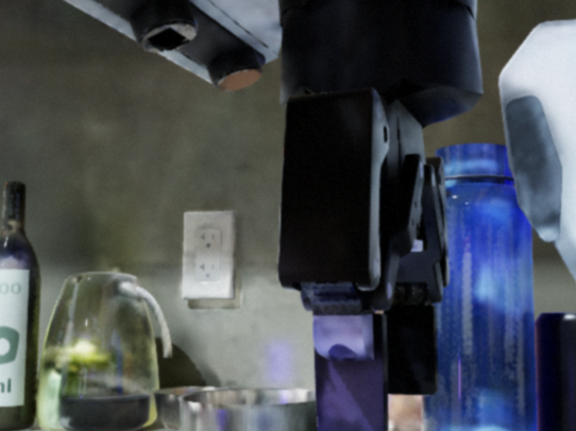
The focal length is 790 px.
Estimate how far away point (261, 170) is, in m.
1.033
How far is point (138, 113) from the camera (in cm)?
107.0
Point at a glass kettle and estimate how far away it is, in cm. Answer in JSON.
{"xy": [98, 345], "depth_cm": 88.3}
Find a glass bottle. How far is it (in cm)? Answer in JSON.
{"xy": [13, 325], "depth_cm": 88.4}
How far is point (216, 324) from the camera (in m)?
1.020
